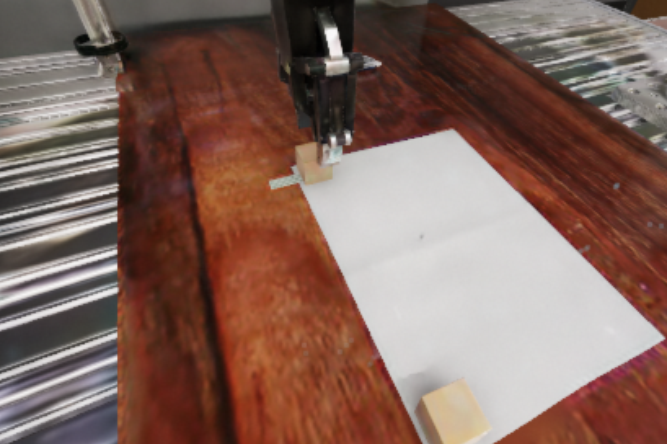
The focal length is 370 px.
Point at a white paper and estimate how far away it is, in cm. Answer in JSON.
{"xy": [441, 296], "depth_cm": 30.1}
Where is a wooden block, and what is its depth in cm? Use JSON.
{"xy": [446, 417], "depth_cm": 21.2}
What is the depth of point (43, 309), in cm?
27.5
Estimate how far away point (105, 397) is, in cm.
24.6
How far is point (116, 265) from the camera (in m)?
0.303
